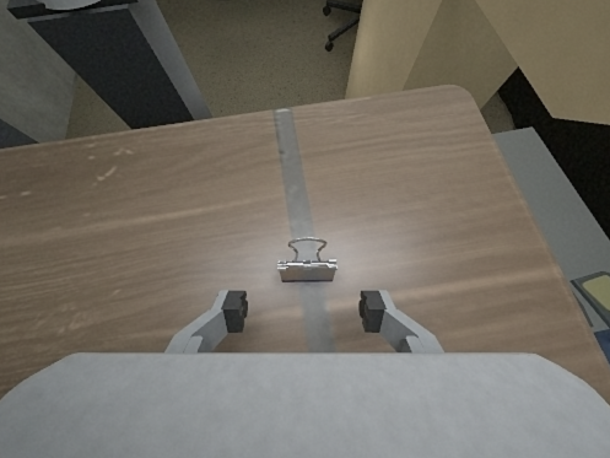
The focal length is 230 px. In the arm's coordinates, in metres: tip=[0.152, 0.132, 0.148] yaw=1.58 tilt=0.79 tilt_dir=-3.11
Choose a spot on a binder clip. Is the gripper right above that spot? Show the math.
Binder clip: at (286, 275)
Going straight down, the gripper lands at: (304, 299)
Gap right in the image ≈ -0.014 m
Gap up in the image ≈ 0.018 m
Image right, in the arm's axes = (cos(yaw), sin(yaw)) = (cos(1.58), sin(1.58)) = (-0.009, 1.000)
Image up, in the arm's axes = (-sin(yaw), cos(yaw)) = (-1.000, -0.009)
Move = gap right × image right + gap up × image up = -0.014 × (-0.009, 1.000) + 0.018 × (-1.000, -0.009) = (-0.018, -0.014) m
Target = tip + move = (0.152, 0.132) + (-0.018, -0.014) = (0.134, 0.118) m
Distance to move = √((-0.018)² + (-0.014)²) = 0.023 m
Lined up (within 0.02 m)? 0.023 ≥ 0.02, so no
